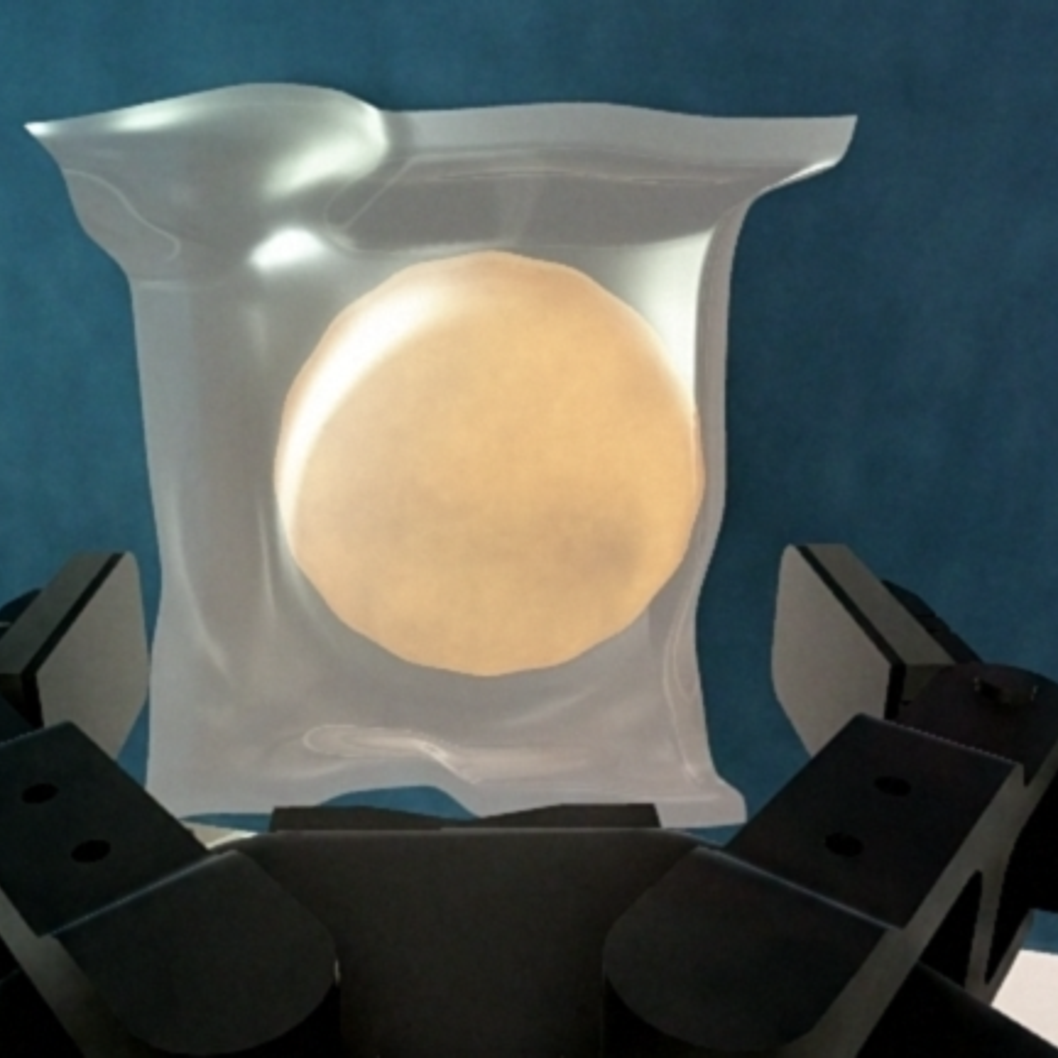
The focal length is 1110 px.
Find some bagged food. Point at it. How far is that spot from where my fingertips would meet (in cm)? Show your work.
Where the fingertips would meet: at (458, 597), depth ≈ 15.5 cm
Bagged food: at (422, 300), depth ≈ 16.2 cm
Ahead = object depth - fingertip depth = 16.2 - 15.5 = 0.7 cm
Right of the fingertips ≈ -0.5 cm
Down from the fingertips ≈ -4.3 cm
Straight-line distance = √(ahead² + right² + down²) = √(0.7² + (-0.5)² + (-4.3)²) = 4.4 cm
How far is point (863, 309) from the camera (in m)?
0.191
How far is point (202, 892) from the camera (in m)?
0.066
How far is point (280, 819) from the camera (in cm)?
8.9
